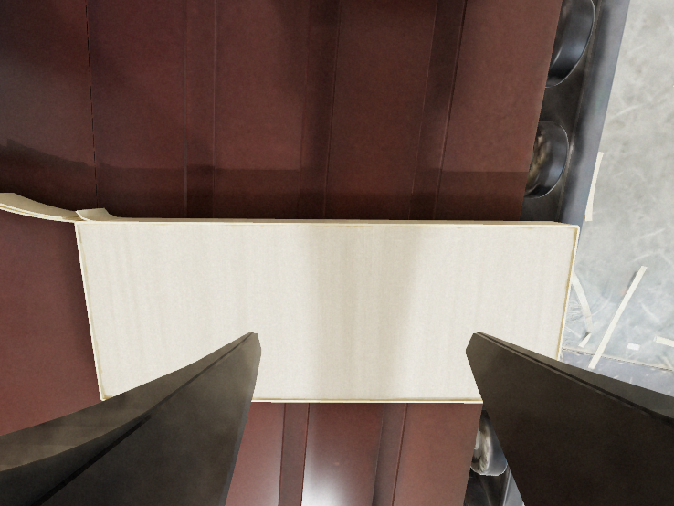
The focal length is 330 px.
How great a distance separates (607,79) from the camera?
206 millimetres

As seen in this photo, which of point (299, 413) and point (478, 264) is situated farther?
point (299, 413)

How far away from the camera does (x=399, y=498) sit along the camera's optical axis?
243mm

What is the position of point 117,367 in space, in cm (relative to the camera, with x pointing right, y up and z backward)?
(-13.2, -6.9, -19.7)

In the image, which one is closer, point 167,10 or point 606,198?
point 167,10

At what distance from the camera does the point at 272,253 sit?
0.606ft

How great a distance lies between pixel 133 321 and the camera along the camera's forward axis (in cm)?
19.2

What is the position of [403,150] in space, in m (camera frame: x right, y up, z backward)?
(0.039, 0.060, -0.195)

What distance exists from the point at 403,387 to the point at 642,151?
1.298m

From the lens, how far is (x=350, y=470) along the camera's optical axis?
23.8 centimetres

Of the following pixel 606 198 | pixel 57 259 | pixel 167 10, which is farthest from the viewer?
pixel 606 198

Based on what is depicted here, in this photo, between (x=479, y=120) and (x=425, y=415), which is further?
(x=425, y=415)

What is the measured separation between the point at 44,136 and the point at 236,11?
13.3cm

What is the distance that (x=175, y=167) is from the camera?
0.196 meters

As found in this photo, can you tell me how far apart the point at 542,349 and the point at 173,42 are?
27.5 cm

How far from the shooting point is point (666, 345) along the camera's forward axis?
3.880 ft

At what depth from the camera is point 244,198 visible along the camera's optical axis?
0.654 feet

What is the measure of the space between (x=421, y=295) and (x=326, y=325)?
2.27 inches

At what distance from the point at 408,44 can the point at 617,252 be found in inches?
51.03

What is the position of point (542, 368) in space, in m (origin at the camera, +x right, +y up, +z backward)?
(0.048, -0.027, -0.077)

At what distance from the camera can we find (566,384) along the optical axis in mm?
69

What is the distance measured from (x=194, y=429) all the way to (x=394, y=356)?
0.485 ft

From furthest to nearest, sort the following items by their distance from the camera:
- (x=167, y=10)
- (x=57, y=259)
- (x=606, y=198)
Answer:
1. (x=606, y=198)
2. (x=57, y=259)
3. (x=167, y=10)
